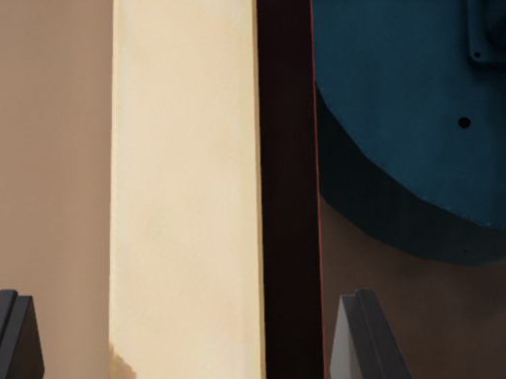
distance from fingertips to the surface at (120,223): 1.1 inches.
distance from fingertips to the surface at (191,45): 2.6 inches.
distance from fingertips to the surface at (196,182): 1.3 inches.
